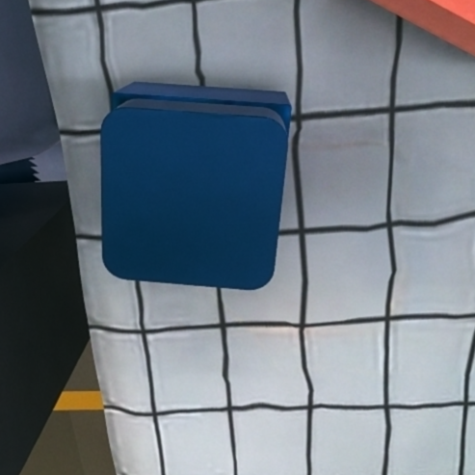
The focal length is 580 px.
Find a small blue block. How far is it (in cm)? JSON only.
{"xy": [220, 213], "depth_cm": 18.8}
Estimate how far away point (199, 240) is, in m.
0.192
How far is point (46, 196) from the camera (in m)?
0.548
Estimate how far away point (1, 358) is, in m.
0.382
